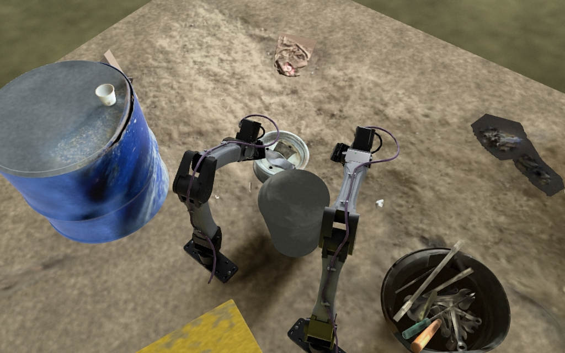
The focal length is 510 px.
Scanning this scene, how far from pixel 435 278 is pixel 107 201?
1.033m

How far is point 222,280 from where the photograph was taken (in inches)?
64.38

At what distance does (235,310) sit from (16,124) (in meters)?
0.817

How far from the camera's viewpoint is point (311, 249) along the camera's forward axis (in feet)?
5.539

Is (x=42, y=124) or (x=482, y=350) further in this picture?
(x=42, y=124)

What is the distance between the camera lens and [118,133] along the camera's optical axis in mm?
1402

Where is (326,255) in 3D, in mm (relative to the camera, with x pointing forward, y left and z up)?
(1340, -117, -208)

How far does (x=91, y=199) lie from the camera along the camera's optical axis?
1503 mm

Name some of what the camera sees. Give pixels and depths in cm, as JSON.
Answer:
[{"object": "blue drum", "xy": [100, 214], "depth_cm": 158.1}, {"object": "dark rag", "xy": [495, 138], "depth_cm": 192.4}, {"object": "brown rag", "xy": [286, 56], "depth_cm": 226.6}]

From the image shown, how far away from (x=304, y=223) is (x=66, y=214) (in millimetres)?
725

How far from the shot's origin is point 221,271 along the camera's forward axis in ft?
5.430

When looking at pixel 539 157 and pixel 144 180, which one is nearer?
pixel 144 180

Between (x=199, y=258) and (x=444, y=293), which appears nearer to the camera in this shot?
(x=444, y=293)

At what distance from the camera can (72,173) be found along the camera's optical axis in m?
1.358

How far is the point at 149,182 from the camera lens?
5.550 ft

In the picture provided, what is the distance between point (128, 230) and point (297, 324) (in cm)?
67.4

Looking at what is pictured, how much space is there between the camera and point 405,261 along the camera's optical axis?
4.919 feet

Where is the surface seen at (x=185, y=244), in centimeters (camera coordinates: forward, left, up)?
(172.0, 32.6, -23.0)
